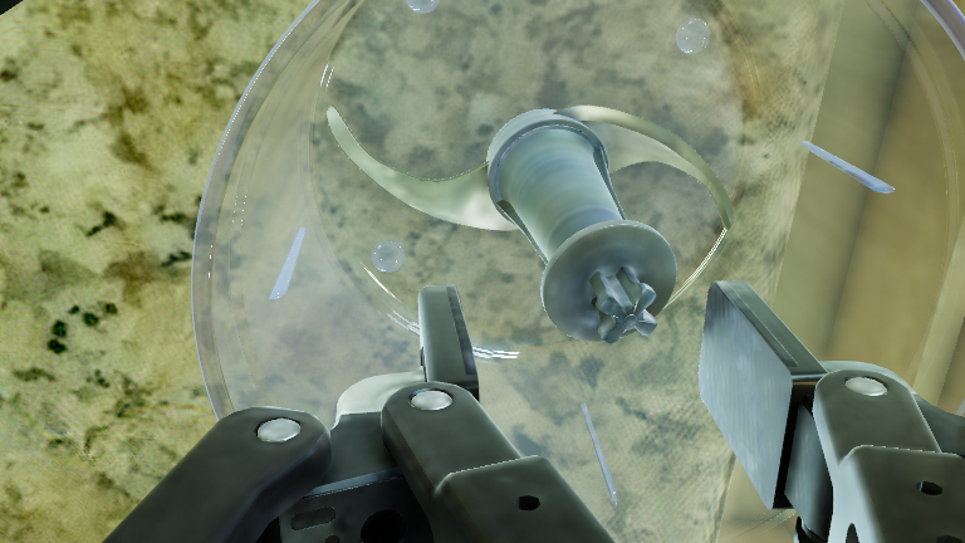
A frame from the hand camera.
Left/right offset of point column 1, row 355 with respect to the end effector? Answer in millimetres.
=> left by 138mm
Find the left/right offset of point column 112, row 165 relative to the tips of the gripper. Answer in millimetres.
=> left by 102mm
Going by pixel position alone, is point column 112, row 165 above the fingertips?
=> yes
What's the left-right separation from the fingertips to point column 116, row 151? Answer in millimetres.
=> left by 101mm
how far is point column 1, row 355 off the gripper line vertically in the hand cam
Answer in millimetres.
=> down by 47mm
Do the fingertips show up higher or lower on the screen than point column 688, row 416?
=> higher
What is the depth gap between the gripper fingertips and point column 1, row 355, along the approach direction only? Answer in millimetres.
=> around 98mm
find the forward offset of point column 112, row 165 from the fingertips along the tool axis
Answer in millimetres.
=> around 97mm
